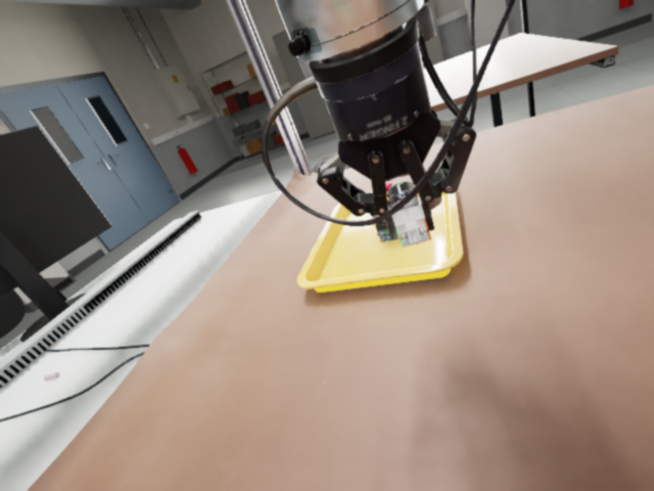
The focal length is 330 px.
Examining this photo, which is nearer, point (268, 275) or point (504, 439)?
point (504, 439)

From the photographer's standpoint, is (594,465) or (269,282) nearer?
(594,465)

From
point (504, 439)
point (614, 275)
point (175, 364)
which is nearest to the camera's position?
point (504, 439)

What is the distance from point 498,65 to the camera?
1776mm

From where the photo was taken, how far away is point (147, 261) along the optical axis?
1.057m

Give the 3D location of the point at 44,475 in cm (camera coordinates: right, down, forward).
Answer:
(-34.6, 28.1, 40.9)

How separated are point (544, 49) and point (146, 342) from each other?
215.1 cm

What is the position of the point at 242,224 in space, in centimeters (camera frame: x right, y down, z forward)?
(-27.0, -6.7, 107.3)

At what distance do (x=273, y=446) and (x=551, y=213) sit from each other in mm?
513

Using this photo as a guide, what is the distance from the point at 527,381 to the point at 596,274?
0.572 ft

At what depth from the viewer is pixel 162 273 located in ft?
3.125

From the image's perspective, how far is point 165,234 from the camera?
1.155 metres

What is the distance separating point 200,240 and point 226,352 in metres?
0.647

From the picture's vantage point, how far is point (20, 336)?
93.6 cm

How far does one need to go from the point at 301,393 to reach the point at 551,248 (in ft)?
1.253

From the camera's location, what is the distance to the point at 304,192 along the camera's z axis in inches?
41.52

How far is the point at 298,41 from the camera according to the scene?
0.650ft

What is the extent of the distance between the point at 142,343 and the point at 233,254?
257mm

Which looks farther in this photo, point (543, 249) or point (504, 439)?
point (543, 249)

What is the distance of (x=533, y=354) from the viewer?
0.336 metres

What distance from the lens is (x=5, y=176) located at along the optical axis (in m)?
0.889

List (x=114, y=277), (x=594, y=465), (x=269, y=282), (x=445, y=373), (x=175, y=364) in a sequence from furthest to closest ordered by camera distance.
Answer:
(x=114, y=277) → (x=269, y=282) → (x=175, y=364) → (x=445, y=373) → (x=594, y=465)

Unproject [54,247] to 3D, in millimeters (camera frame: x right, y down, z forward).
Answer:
(-785, 4, 964)
